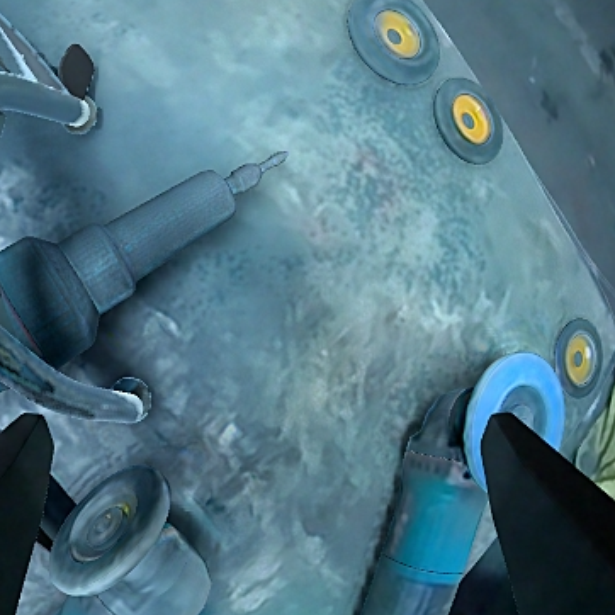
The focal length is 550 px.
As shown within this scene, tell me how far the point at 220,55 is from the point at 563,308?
15.29 inches

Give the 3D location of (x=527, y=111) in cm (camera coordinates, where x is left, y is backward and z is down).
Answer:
(-57.1, -127.3, -48.1)

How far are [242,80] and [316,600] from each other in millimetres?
388

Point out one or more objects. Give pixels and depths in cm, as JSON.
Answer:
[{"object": "angle grinder", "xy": [140, 612], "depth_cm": 26.2}, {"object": "yellow centred grinding disc", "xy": [422, 60], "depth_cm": 44.4}]

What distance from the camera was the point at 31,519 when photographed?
0.293ft

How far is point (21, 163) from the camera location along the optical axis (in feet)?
1.00

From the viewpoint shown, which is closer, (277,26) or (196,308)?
(196,308)

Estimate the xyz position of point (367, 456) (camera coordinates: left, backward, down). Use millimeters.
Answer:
(-45, -403, 111)

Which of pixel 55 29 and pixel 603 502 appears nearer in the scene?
pixel 603 502

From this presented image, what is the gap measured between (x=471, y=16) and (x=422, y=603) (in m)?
1.32

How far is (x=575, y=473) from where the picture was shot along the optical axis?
0.09 metres

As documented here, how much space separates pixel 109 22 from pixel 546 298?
44.4 centimetres

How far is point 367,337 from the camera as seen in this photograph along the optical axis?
41.0cm

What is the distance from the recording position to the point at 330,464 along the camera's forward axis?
38.9 centimetres

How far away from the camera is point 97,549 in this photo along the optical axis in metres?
0.27

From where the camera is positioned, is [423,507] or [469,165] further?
[469,165]

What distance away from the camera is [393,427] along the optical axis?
415 mm

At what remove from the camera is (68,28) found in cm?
32.0
